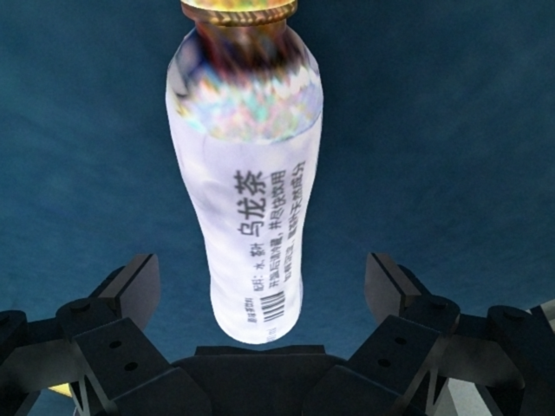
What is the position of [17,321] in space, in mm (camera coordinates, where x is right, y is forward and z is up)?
(-68, 92, -30)

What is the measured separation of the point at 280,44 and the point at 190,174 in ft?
0.195

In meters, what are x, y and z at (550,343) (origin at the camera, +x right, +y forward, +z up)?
(0.065, 0.085, -0.033)

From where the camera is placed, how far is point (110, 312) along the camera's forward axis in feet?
0.316

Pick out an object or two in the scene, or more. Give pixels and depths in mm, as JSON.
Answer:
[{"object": "white bottle", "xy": [241, 191], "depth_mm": 136}]

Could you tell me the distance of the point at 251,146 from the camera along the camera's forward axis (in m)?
0.122

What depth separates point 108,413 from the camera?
6.3 centimetres

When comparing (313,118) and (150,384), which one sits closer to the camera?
(150,384)

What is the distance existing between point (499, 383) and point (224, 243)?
116 mm

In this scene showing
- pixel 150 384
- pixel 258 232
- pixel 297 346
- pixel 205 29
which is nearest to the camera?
pixel 150 384

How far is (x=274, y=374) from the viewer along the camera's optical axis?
0.248 ft

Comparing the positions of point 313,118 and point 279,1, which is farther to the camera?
point 313,118

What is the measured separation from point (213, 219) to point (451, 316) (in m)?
0.099

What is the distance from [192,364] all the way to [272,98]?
8.1 cm

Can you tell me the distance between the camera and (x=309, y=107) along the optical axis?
125mm

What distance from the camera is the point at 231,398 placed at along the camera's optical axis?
6.9 cm

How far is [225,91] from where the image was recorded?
0.113 meters

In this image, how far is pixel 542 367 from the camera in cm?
7.7
